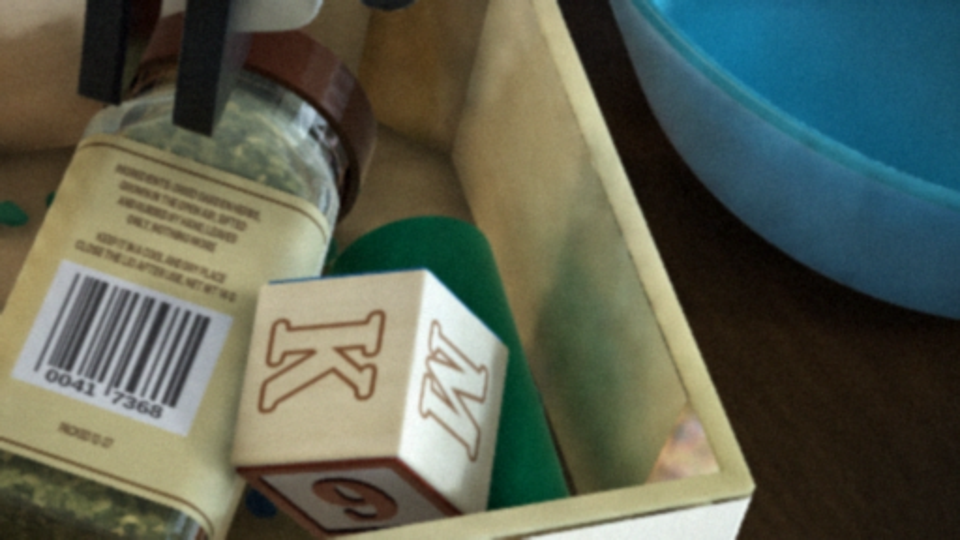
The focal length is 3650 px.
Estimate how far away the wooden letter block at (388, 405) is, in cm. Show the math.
True size ≈ 4.0 cm
Opposite edges: (243, 385), (498, 420)
Size in the image = √((498 - 243)² + (420 - 385)²) = 257 px
Depth = focal length · true size / size in the image = 3650 · 4.0 / 257 = 56.8 cm
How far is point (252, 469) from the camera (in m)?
0.548
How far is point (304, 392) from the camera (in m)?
0.549
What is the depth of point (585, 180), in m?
0.584
